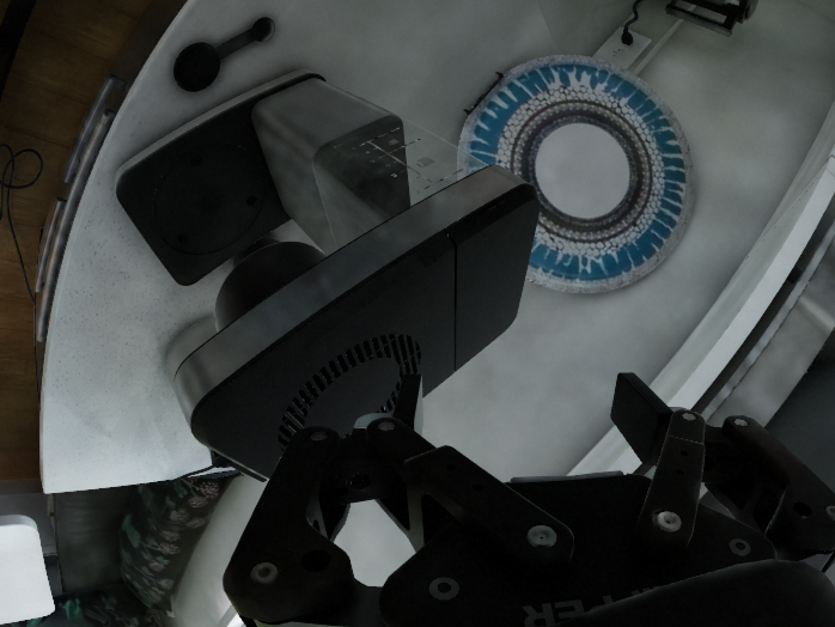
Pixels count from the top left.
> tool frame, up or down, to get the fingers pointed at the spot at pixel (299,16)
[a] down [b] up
b
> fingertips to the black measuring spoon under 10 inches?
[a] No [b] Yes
a
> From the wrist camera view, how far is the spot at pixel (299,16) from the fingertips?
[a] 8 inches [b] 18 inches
b
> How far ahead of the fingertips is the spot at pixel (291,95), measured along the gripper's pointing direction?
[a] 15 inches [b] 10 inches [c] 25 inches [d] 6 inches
b
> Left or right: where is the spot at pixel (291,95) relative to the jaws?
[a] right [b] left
b
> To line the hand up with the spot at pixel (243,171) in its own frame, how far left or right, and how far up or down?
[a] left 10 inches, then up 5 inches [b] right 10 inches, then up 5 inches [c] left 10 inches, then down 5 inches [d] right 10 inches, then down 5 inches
a
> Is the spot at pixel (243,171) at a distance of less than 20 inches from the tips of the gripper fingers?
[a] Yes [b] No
a
